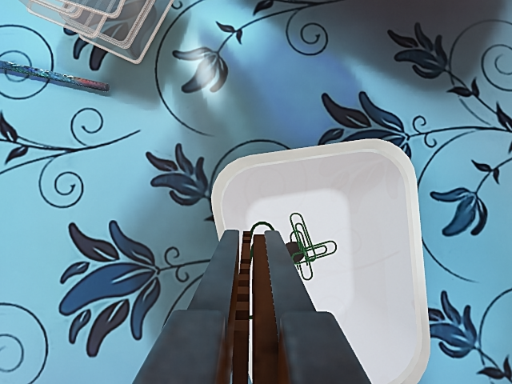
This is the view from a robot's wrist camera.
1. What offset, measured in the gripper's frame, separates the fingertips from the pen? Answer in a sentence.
The move is 14.7 cm left, 7.5 cm up and 10.5 cm forward.
